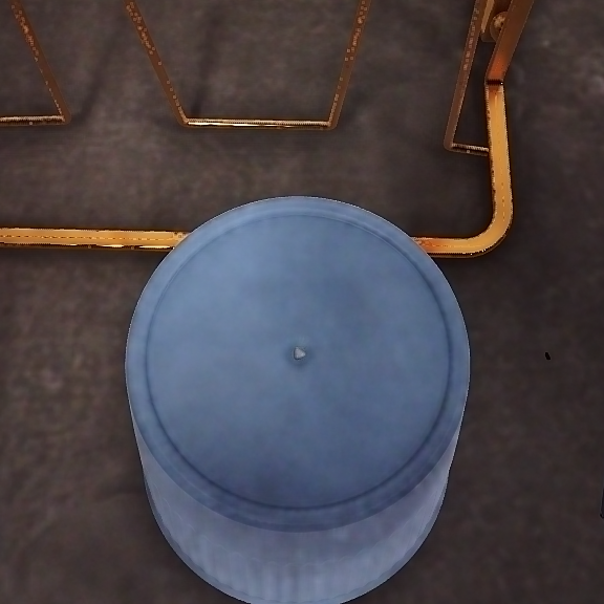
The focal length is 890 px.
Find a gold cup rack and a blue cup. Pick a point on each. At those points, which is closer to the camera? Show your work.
Gold cup rack: at (507, 34), depth ≈ 25.6 cm
Blue cup: at (276, 438), depth ≈ 14.1 cm
Comparison: 14.1 < 25.6
Closer to the camera: blue cup
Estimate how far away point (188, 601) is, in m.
0.23
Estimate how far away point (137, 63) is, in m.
0.28
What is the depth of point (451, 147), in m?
0.27
